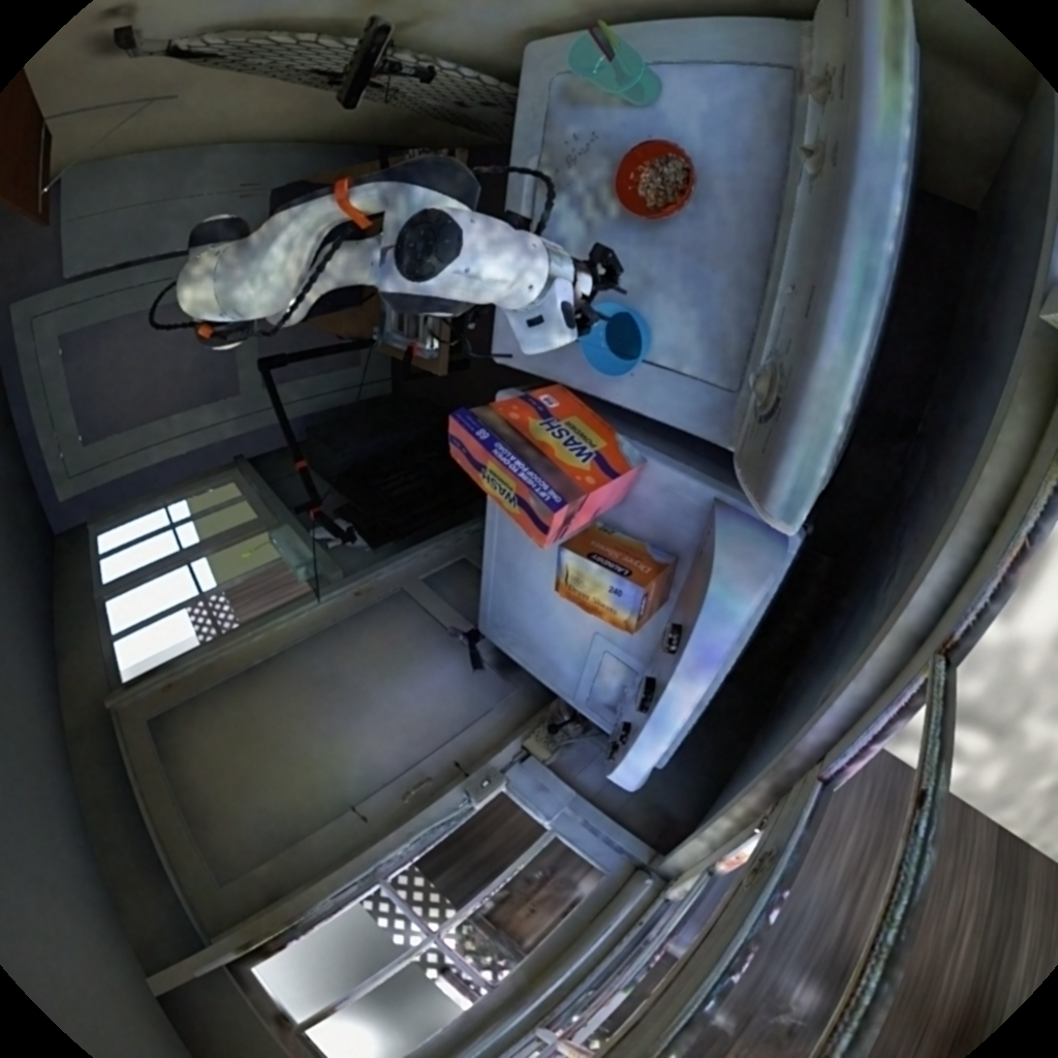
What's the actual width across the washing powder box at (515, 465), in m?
0.251

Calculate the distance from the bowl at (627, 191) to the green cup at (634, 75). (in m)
0.184

